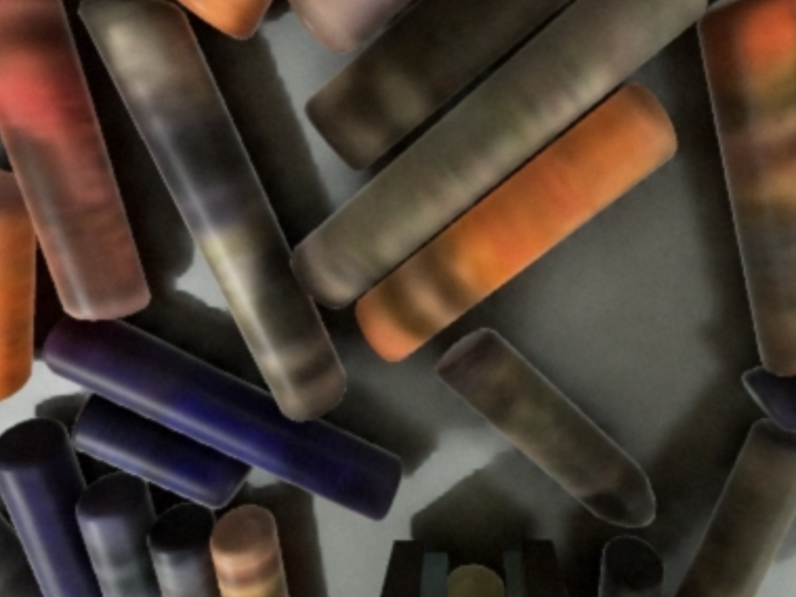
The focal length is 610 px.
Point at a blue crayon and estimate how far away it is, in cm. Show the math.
Location: (202, 387)
Endpoints: (52, 331), (396, 490)
Size in the image = sqrt((396 - 52)^2 + (490 - 331)^2) = 379 px
True size ≈ 4.1 cm
Distance from the camera = focal length * true size / size in the image = 610 * 4.1 / 379 = 6.6 cm
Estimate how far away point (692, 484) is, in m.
0.081
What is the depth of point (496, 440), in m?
0.078
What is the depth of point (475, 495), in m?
0.081
